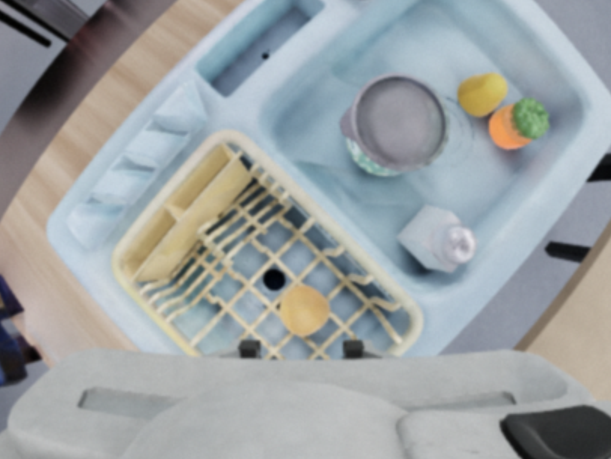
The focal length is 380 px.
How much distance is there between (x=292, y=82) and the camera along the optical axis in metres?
0.24

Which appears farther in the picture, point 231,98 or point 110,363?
point 231,98

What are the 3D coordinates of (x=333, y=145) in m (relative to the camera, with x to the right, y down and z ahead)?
(0.021, -0.064, 0.286)

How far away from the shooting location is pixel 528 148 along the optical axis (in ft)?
0.93

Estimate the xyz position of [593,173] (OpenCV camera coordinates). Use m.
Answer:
(0.518, -0.105, 0.548)

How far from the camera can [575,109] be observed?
241mm

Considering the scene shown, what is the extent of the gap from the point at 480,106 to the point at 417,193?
0.09 metres

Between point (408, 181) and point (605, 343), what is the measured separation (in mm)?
329

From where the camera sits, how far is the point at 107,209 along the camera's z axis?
0.22 m

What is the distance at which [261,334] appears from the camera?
293mm

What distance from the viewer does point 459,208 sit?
11.27 inches

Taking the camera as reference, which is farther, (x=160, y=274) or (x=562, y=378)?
(x=160, y=274)

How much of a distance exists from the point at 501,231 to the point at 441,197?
0.202ft

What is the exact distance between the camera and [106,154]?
235 mm

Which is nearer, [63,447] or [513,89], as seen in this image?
[63,447]

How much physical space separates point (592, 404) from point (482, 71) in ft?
0.94

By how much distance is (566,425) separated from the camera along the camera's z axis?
6.2cm

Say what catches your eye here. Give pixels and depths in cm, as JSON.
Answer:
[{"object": "white salt shaker", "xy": [440, 249], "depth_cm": 21.9}, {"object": "yellow dish rack", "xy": [178, 221], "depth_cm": 23.0}, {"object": "orange toy vegetable", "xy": [503, 127], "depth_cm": 25.9}]
